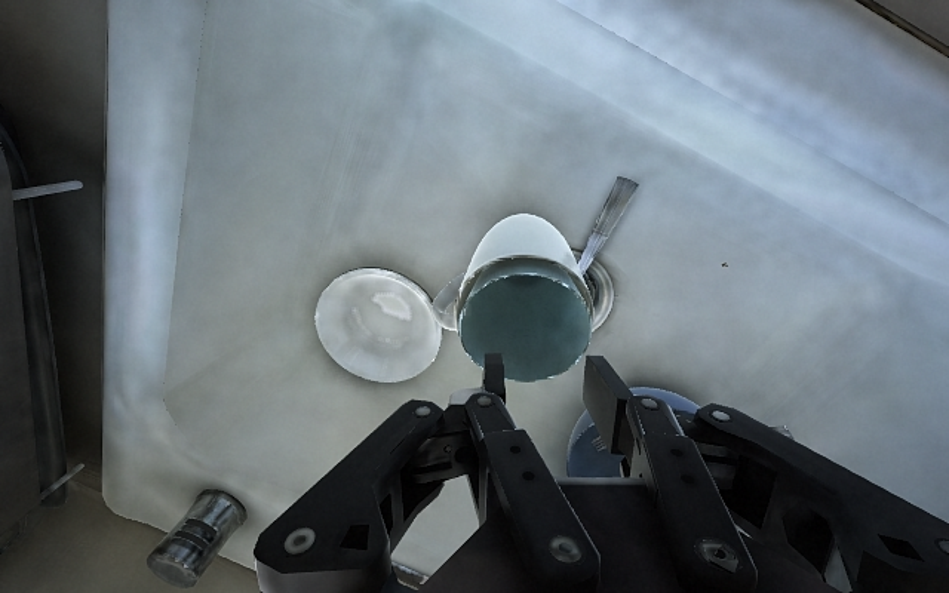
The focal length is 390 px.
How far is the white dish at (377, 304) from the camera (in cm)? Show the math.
Actual size ≈ 13.7 cm
Edge pixels: (320, 295), (437, 353)
Size in pixels = sqrt((437 - 320)^2 + (353 - 295)^2) = 131 px
Depth = focal length * actual size / size in pixels = 390 * 13.7 / 131 = 40.8 cm
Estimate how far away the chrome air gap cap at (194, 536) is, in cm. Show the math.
Actual size ≈ 3.9 cm
Edge pixels: (178, 523), (217, 554)
Size in pixels = sqrt((217 - 178)^2 + (554 - 523)^2) = 50 px
Depth = focal length * actual size / size in pixels = 390 * 3.9 / 50 = 30.4 cm
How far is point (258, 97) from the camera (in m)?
0.237
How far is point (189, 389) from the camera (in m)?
0.327
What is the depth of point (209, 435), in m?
0.338
